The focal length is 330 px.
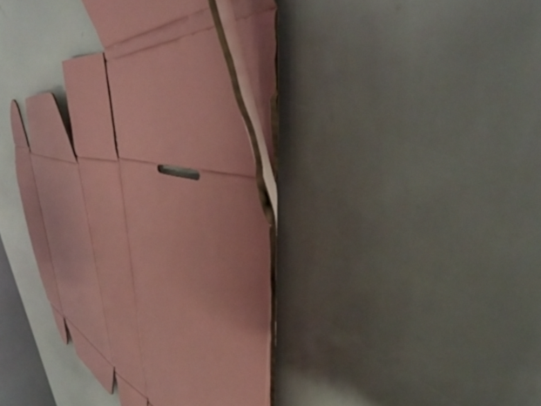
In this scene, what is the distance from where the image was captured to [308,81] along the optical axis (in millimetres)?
90

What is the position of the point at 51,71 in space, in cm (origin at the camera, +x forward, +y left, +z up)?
(19.3, 12.5, 7.2)

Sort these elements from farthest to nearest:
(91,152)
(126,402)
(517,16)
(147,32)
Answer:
(126,402) > (91,152) > (147,32) > (517,16)

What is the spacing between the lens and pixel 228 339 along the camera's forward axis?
12.2 centimetres

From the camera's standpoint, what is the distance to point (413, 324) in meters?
0.080

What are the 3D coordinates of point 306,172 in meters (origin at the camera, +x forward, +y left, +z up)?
(0.094, -0.010, 0.007)

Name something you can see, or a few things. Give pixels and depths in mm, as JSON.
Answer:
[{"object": "pink cardboard box", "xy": [183, 66], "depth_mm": 113}]

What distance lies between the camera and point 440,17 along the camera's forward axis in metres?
0.071

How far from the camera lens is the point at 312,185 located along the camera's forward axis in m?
0.093

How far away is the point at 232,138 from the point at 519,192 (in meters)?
0.072

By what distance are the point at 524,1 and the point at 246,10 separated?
58mm

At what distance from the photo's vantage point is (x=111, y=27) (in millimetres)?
135

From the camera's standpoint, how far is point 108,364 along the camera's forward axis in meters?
0.215

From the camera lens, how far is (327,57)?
86mm

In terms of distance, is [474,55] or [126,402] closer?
[474,55]

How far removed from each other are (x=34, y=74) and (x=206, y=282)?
0.609 ft

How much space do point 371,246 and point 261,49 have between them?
57 millimetres

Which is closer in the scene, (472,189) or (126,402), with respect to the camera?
(472,189)
